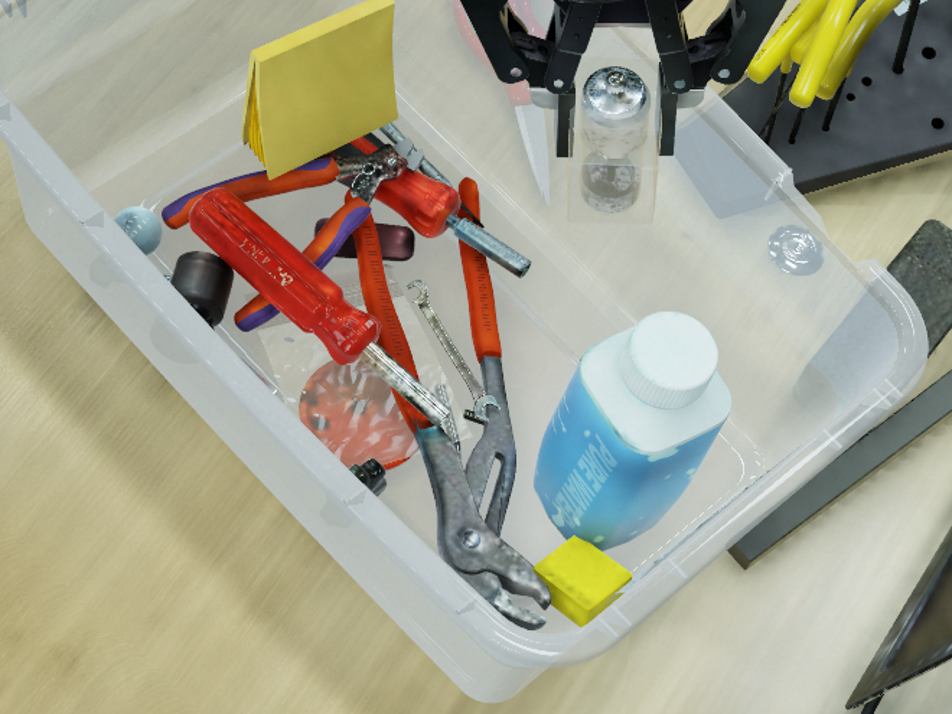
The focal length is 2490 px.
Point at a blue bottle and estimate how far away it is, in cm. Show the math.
Location: (629, 482)
Opposite edges: (554, 411), (690, 481)
Apparent size = √((690 - 554)² + (481 - 411)²) = 153 px
Real size ≈ 7.2 cm
Depth = focal length × real size / apparent size = 2490 × 7.2 / 153 = 117.2 cm
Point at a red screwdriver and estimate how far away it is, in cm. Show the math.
Location: (307, 294)
Opposite edges: (199, 199), (445, 420)
Apparent size = √((445 - 199)² + (420 - 199)²) = 331 px
Real size ≈ 15.6 cm
Depth = focal length × real size / apparent size = 2490 × 15.6 / 331 = 117.4 cm
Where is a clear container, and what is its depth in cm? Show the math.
Location: (610, 198)
Opposite edges: (566, 190), (656, 195)
Apparent size = √((656 - 566)² + (195 - 190)²) = 90 px
Real size ≈ 4.0 cm
Depth = focal length × real size / apparent size = 2490 × 4.0 / 90 = 110.7 cm
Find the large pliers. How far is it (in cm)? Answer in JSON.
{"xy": [502, 567], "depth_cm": 115.9}
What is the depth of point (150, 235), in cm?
118.8
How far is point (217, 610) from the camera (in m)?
1.134
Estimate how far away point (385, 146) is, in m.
1.226
